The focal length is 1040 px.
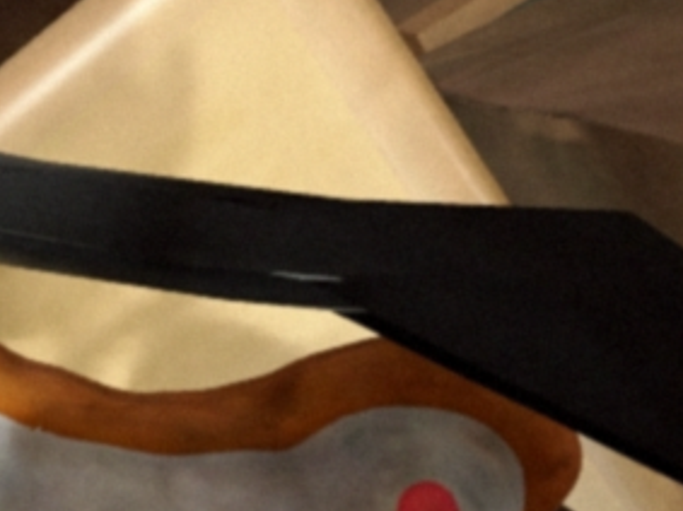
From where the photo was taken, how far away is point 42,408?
0.12 m

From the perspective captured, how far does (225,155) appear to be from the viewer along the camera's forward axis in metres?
0.26

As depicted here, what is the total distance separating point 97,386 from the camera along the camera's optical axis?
0.446 feet

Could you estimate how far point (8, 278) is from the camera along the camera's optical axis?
0.26 meters

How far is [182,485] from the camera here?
125 millimetres

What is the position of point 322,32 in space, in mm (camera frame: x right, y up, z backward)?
(-6, 53, -260)

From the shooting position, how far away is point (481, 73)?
1.615 ft

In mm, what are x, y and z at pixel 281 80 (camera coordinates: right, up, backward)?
(-16, 42, -261)

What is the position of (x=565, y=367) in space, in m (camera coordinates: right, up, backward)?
(0.009, -0.005, -0.045)

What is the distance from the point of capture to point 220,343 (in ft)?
0.90

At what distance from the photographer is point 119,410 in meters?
0.13

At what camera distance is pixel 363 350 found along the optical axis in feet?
0.44
